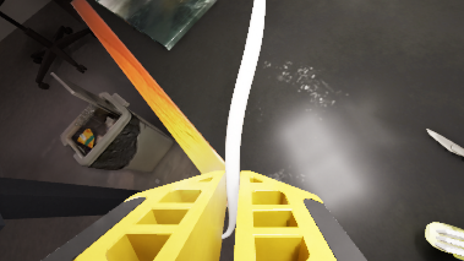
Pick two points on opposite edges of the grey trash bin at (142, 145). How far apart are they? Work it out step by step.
Physical size ≈ 28.5 cm
Edge pixels: (73, 155), (122, 98)
Apparent size = √((122 - 73)² + (155 - 98)²) = 75 px
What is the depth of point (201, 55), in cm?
23.5
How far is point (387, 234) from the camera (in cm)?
13.8
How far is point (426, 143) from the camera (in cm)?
15.2
